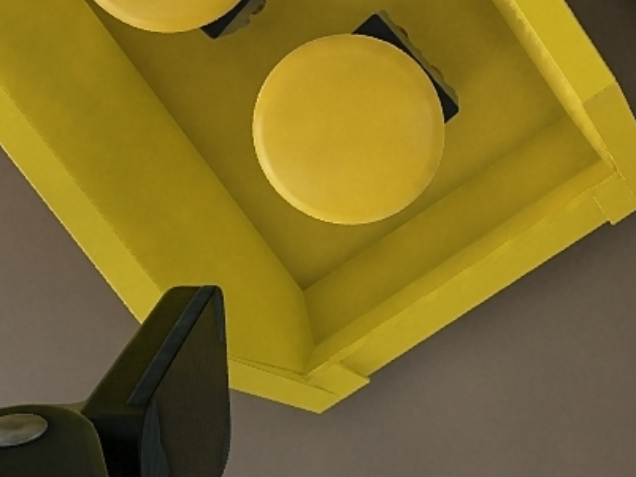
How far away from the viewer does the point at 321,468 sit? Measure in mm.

310 mm

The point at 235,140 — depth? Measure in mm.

283 mm

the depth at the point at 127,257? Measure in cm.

21.7 cm

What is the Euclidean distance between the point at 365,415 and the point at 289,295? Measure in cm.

4.9 cm

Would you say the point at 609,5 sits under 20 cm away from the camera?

no

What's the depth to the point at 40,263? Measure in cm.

30.4 cm

